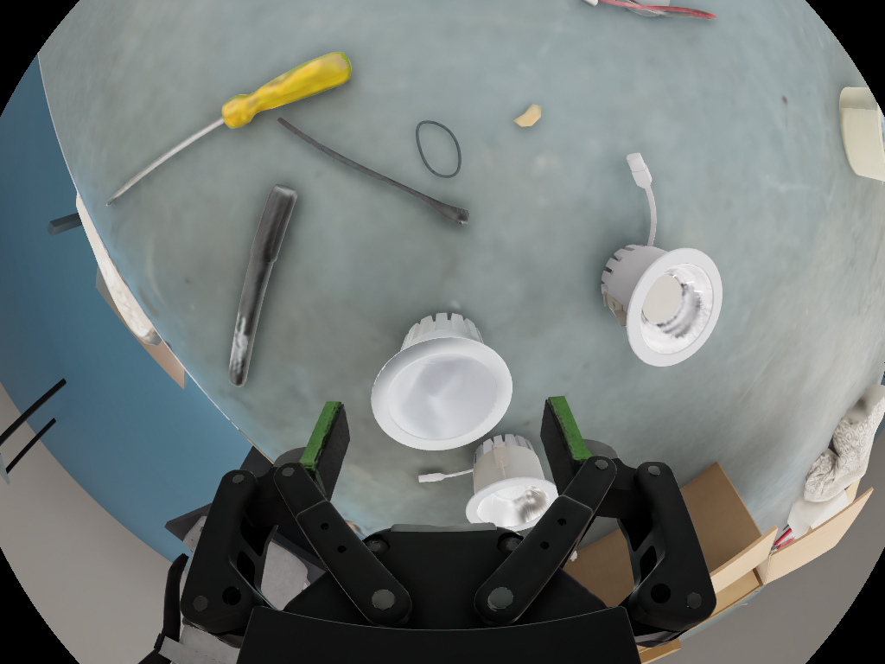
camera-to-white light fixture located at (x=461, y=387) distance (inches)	7.0
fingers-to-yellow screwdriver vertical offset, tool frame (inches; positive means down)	-6.2
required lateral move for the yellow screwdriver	left
